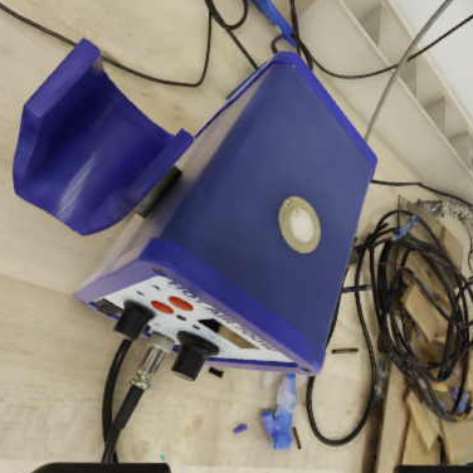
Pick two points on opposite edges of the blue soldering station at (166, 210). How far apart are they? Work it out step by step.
Actual size ≈ 16.3 cm
Opposite edges: (26, 202), (358, 223)
Size in the image = √((358 - 26)² + (223 - 202)²) = 333 px
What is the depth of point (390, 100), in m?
0.476
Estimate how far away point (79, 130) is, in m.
0.144
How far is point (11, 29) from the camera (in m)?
0.217
